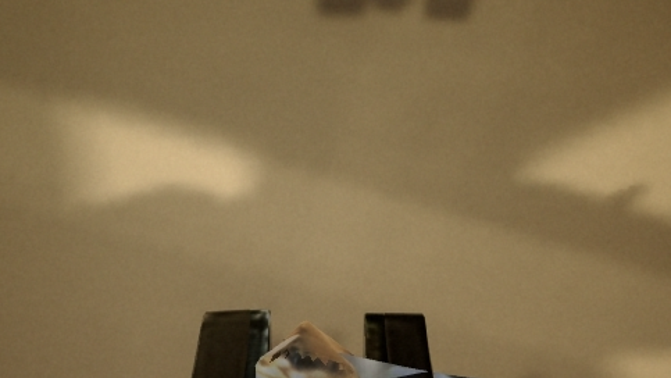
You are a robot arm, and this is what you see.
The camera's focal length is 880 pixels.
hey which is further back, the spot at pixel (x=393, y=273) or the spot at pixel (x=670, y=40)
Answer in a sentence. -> My answer is the spot at pixel (x=393, y=273).
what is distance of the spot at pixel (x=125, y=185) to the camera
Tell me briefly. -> 0.171 m from the camera.
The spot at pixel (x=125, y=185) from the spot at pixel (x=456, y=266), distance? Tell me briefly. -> Around 0.068 m.
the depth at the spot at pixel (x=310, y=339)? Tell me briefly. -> Estimated at 0.083 m.
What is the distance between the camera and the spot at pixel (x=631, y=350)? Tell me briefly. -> About 0.188 m from the camera.
